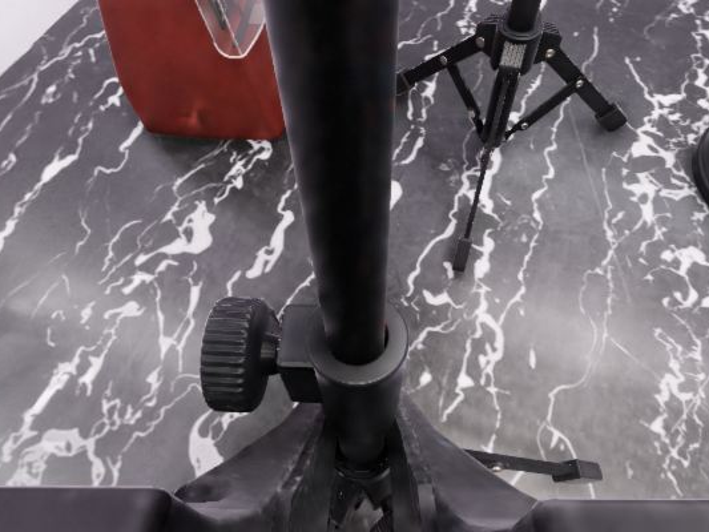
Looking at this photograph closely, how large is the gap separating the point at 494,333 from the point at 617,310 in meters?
0.072

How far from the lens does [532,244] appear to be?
29.9 centimetres

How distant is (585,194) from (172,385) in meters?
0.277

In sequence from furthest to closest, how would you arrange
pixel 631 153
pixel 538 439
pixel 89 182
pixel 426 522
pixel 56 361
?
pixel 89 182 → pixel 631 153 → pixel 56 361 → pixel 538 439 → pixel 426 522

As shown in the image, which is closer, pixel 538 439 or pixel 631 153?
pixel 538 439

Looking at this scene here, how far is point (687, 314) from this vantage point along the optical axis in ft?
0.889

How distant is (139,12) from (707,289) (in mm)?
362

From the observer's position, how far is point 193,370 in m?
0.279

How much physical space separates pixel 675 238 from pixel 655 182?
0.138ft

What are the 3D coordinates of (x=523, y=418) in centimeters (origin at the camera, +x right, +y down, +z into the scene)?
(8.8, 7.9, 25.3)

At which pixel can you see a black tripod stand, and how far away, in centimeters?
[322, 85], 3.7 centimeters

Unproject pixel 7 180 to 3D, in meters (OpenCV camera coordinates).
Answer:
(-0.247, -0.061, 0.357)

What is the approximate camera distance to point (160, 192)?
1.118 feet

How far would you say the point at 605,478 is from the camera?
0.237 meters

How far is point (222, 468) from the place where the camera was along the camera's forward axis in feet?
0.266

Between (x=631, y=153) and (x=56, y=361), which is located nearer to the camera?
(x=56, y=361)

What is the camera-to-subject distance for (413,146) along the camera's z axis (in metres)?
0.342

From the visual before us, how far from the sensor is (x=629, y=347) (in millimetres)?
265
